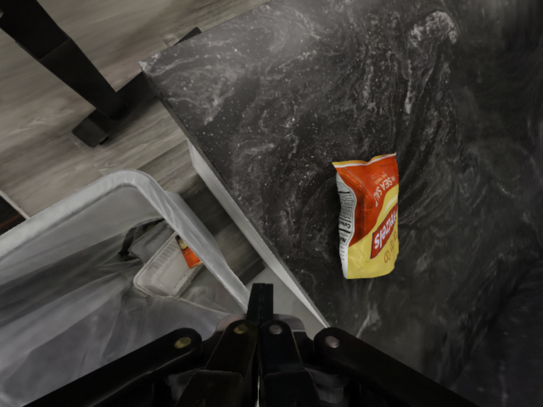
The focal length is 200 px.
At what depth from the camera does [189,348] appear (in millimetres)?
63

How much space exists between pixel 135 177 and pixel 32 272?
13.37 inches

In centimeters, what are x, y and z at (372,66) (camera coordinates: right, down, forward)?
(12.0, -16.4, 24.1)

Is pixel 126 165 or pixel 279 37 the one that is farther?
pixel 126 165

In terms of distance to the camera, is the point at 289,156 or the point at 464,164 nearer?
the point at 289,156

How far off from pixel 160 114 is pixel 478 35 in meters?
1.03

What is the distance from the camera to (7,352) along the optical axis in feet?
1.03

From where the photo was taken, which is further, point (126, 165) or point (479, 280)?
point (126, 165)

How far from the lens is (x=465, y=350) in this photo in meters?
0.34

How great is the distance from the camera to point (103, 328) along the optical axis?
0.45m

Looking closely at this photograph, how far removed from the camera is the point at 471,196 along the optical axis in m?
0.32

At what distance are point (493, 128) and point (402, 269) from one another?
0.944 ft

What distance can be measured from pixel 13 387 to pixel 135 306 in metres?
0.25

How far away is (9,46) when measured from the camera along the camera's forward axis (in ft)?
2.43

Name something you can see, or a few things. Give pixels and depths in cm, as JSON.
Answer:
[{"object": "chips packet", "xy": [365, 250], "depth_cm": 20.7}]

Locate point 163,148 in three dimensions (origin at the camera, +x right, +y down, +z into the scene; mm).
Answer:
(-498, -252, 930)

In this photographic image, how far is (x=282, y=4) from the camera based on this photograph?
20.0 centimetres

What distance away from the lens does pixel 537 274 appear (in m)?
0.40
